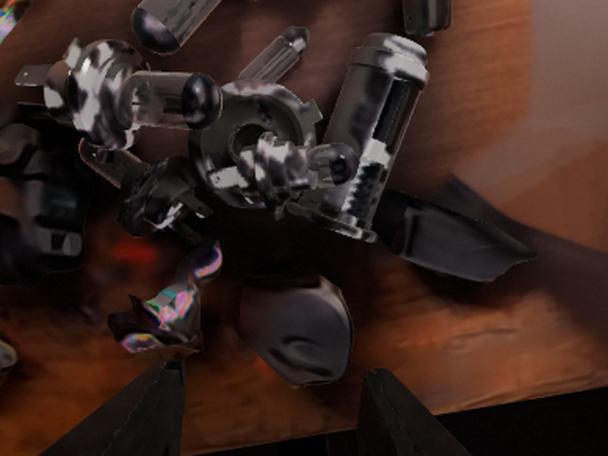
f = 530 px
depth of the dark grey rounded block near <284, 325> 18.0 centimeters
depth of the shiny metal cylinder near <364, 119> 16.1 centimeters
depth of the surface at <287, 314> 17.9 centimeters
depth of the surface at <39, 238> 16.2 centimeters
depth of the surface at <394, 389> 8.6 centimeters
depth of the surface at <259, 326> 18.3 centimeters
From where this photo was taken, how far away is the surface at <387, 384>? 8.8 centimeters
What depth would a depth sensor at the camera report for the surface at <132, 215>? 16.4 centimeters
